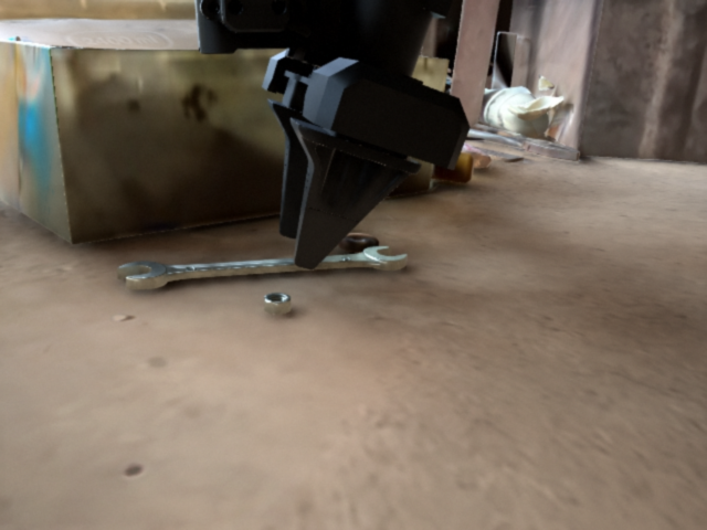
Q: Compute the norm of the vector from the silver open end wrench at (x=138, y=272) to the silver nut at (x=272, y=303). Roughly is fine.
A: About 8 cm
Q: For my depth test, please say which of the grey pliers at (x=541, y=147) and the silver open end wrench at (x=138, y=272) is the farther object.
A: The grey pliers
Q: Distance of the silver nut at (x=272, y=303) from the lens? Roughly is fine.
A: About 30 cm
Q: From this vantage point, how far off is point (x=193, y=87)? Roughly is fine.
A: About 40 cm
